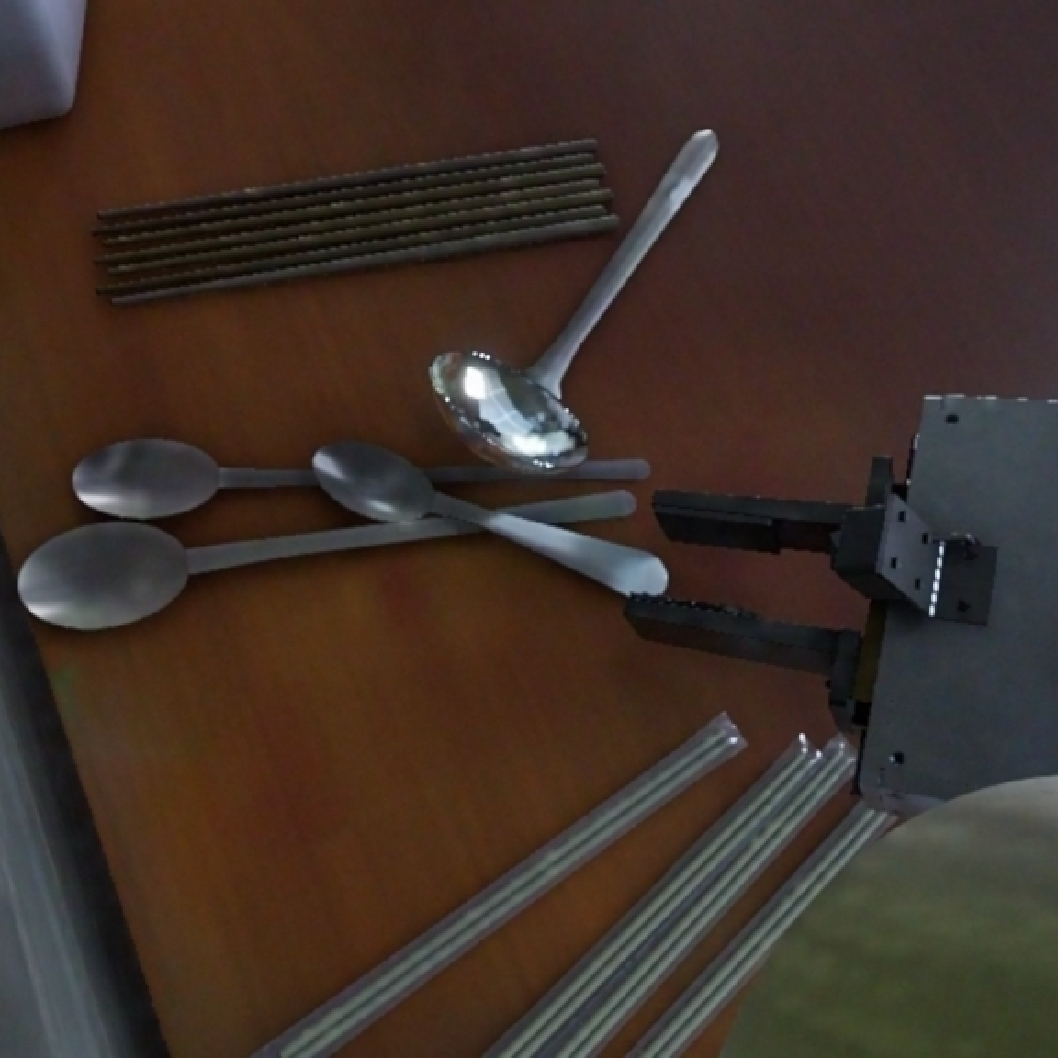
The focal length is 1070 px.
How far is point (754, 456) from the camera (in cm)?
47.1
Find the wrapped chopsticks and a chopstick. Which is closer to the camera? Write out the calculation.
Wrapped chopsticks: at (425, 959), depth ≈ 38.1 cm
Chopstick: at (539, 177), depth ≈ 48.9 cm
Comparison: 38.1 < 48.9
Closer: wrapped chopsticks
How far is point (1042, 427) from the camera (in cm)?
36.3
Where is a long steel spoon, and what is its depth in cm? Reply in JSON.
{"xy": [111, 566], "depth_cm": 40.7}
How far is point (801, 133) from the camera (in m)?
0.53
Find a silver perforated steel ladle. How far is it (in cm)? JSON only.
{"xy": [529, 432], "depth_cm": 45.2}
